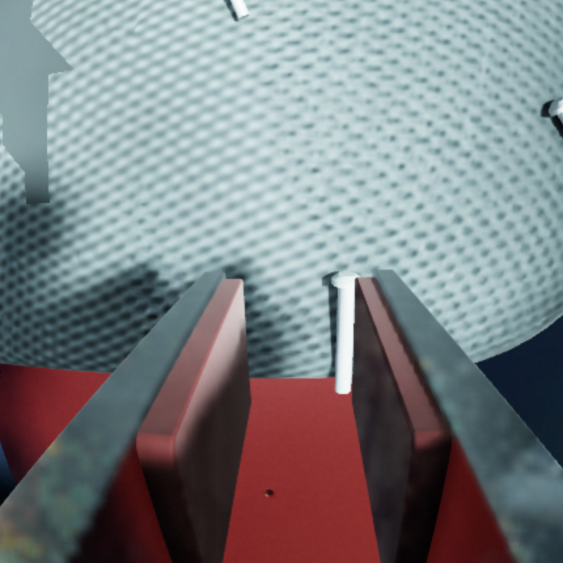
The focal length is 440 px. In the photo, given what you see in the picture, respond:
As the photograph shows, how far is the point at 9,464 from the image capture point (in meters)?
0.507

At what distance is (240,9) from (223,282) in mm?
77

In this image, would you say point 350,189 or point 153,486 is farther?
point 350,189

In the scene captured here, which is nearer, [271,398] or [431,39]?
[431,39]

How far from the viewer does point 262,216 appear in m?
0.116

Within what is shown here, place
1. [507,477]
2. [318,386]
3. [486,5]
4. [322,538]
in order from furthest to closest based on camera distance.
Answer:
[322,538]
[318,386]
[486,5]
[507,477]

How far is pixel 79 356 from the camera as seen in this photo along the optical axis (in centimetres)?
12.9

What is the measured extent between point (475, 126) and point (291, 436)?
421 millimetres

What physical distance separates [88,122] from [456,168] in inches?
4.06

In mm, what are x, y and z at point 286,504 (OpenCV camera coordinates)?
(1, 269, 491)

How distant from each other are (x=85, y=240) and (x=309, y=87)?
7.6cm

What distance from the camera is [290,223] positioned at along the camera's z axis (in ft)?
0.379

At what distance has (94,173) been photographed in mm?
116

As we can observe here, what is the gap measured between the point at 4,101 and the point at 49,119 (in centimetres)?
2.0

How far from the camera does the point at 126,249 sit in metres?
0.120

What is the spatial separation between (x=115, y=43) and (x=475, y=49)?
0.101 m

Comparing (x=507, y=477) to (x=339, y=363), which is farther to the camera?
(x=339, y=363)

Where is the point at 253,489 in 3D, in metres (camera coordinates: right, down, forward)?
(-0.037, 0.245, 0.487)

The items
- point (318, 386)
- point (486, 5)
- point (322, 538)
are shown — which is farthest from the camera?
point (322, 538)

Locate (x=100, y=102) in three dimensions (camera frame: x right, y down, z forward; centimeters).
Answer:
(-5.2, -4.9, 11.1)

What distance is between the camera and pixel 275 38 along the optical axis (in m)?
0.105

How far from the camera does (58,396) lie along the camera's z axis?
47.3cm

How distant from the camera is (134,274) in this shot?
0.122m
